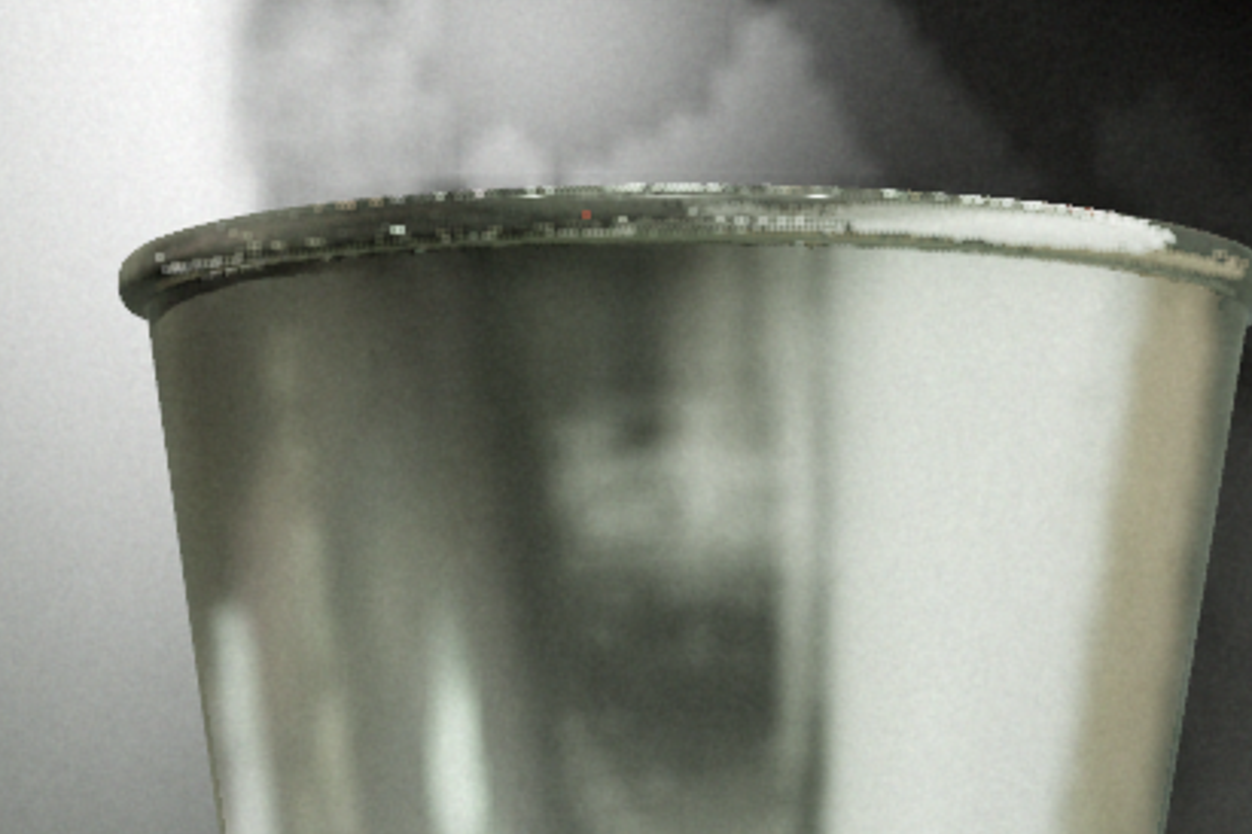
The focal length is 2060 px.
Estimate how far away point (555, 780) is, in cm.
9.8
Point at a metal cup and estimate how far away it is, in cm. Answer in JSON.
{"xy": [854, 768], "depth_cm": 9.8}
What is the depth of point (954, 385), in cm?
9.8
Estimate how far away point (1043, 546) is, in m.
0.101
